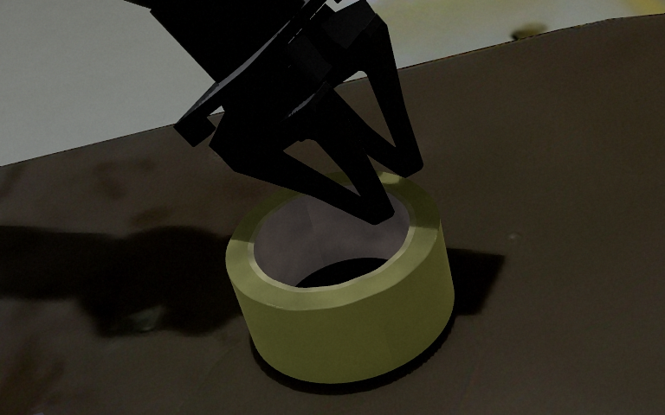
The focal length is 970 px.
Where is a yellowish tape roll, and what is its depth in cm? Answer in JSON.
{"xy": [416, 297], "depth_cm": 42.8}
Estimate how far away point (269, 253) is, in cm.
47.8
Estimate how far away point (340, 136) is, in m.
0.433
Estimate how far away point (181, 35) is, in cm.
44.2
